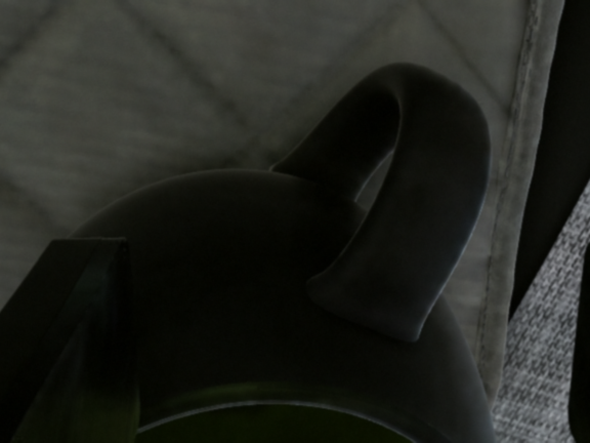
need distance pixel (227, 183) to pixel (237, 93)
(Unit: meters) About 0.045 m.
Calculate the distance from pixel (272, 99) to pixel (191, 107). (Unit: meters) I'd say 0.020 m.
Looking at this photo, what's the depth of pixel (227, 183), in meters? Depth: 0.187 m.
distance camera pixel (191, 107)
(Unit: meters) Depth: 0.225 m.
